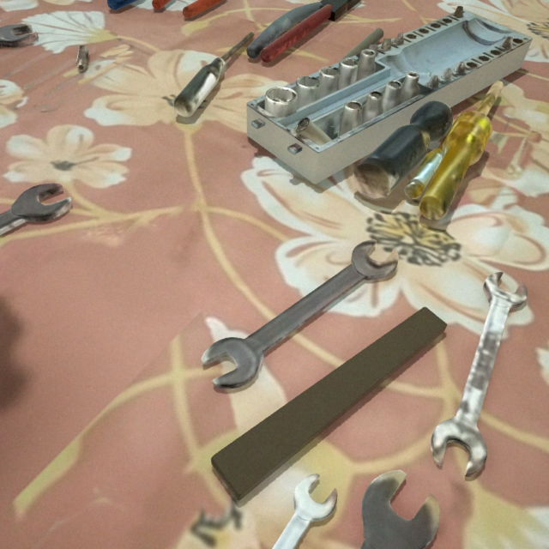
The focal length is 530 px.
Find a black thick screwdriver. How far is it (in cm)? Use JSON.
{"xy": [378, 186], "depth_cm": 26.8}
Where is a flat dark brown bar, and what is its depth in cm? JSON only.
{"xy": [329, 393], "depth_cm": 19.9}
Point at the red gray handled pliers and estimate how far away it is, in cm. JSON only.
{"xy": [262, 44], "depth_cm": 37.2}
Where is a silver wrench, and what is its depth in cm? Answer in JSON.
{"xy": [467, 432], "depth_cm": 19.2}
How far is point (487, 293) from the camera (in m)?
0.24
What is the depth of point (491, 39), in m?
0.37
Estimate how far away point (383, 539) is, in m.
0.17
